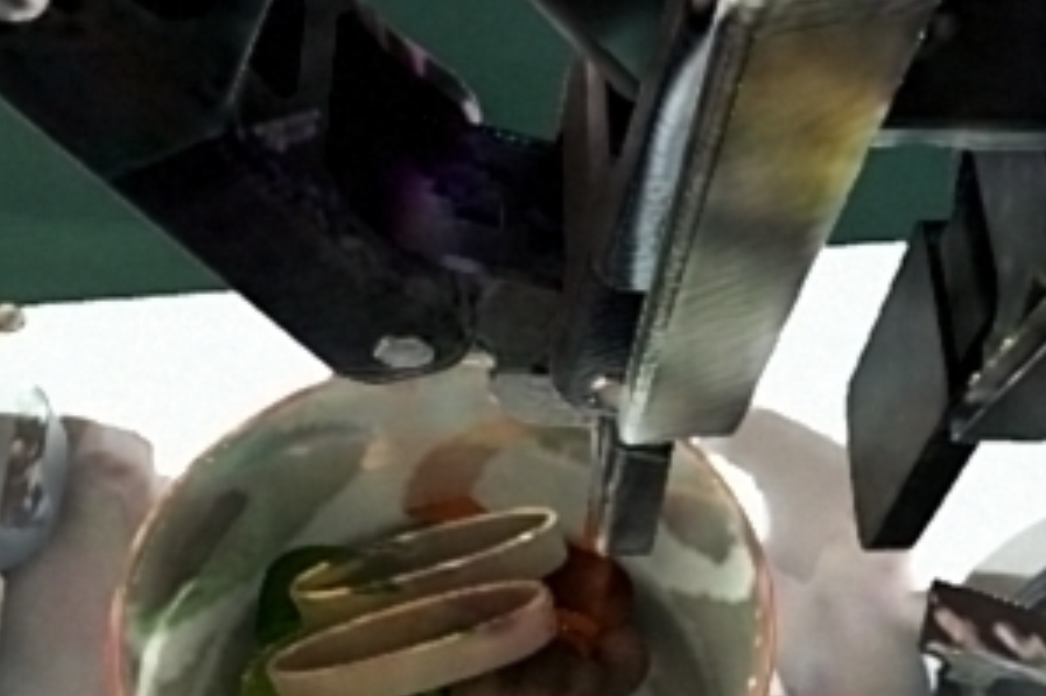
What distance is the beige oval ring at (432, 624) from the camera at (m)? 0.297 m, roughly.
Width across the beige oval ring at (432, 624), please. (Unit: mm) Roughly 18 mm.
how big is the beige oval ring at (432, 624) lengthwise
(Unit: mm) I'd put the beige oval ring at (432, 624) at 56 mm.
